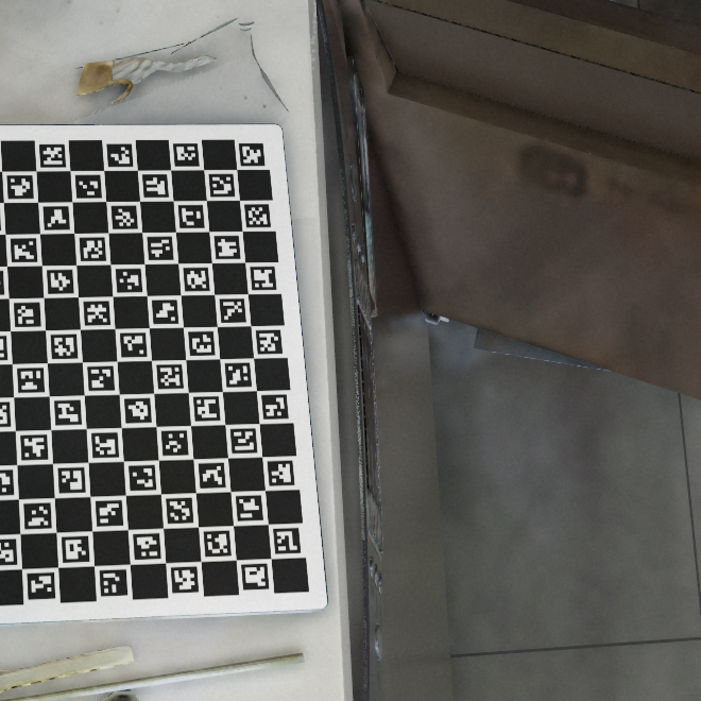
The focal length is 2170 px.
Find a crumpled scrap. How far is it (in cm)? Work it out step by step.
Position in the image: (214, 78)
Endpoints: (82, 70), (263, 70)
Apparent size = 263 - 82 = 181 px
Actual size ≈ 11.3 cm
Distance = focal length × actual size / apparent size = 2170 × 11.3 / 181 = 135.5 cm
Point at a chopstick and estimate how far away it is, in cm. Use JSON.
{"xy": [228, 668], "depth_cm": 121.8}
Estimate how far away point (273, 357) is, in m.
1.263
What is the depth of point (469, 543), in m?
2.111
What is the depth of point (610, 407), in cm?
212.9
